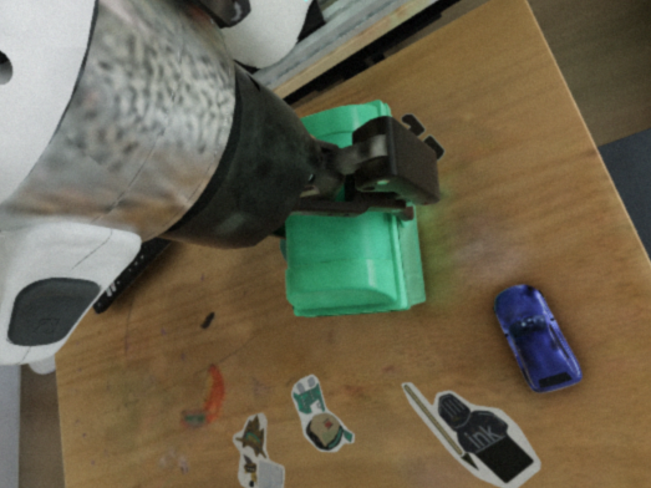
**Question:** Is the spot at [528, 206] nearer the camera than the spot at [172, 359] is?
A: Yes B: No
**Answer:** A

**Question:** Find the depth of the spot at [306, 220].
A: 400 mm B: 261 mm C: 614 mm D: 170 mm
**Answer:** B

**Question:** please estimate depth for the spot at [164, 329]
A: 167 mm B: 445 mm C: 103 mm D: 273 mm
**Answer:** B

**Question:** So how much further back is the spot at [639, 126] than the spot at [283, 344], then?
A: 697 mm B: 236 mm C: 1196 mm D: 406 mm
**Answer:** A

